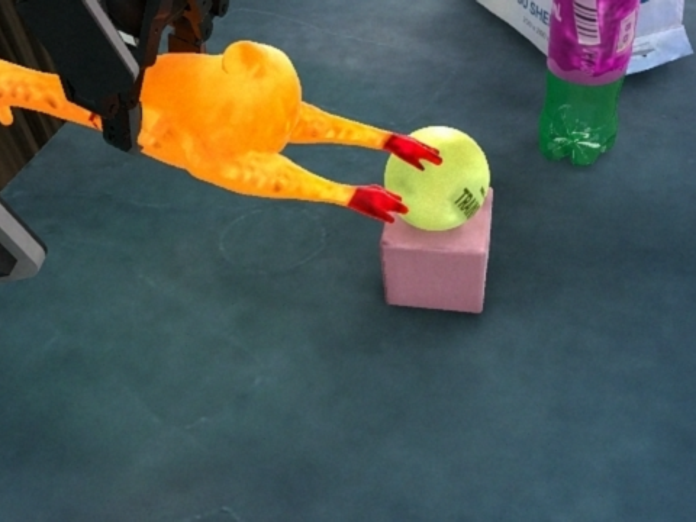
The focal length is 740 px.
What depth does the camera see the green plastic bottle at column 590, row 50 at (cm)? A rough figure will do.

about 56 cm

Do you think point column 437, row 186 or the yellow rubber chicken at column 221, row 100 is closer to the camera?

the yellow rubber chicken at column 221, row 100

How much is the distance from the yellow rubber chicken at column 221, row 100 to the green plastic bottle at column 590, row 50 (cm)? A rough figure will do.

about 31 cm

